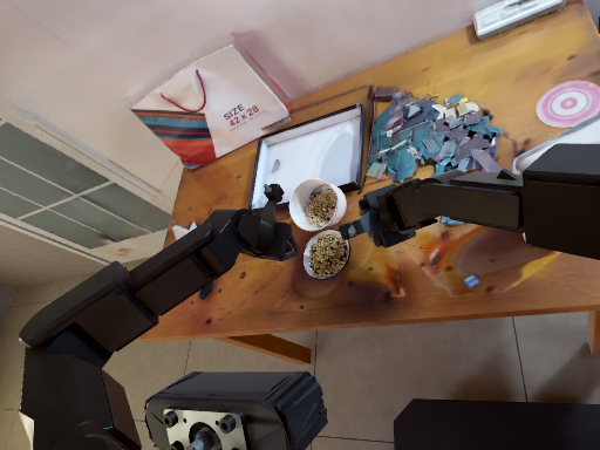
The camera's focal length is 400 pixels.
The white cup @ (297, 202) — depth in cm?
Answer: about 93.5 centimetres
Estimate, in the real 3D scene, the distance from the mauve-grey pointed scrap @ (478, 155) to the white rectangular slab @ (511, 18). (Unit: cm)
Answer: about 34.2 centimetres
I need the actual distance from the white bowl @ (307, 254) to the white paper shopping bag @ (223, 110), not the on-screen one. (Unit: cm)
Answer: about 54.9 centimetres
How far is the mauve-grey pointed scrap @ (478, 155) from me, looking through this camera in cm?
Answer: about 80.7 centimetres
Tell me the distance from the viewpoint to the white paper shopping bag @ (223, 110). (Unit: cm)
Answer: about 118.3 centimetres
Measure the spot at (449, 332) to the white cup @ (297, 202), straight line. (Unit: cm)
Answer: about 84.2 centimetres
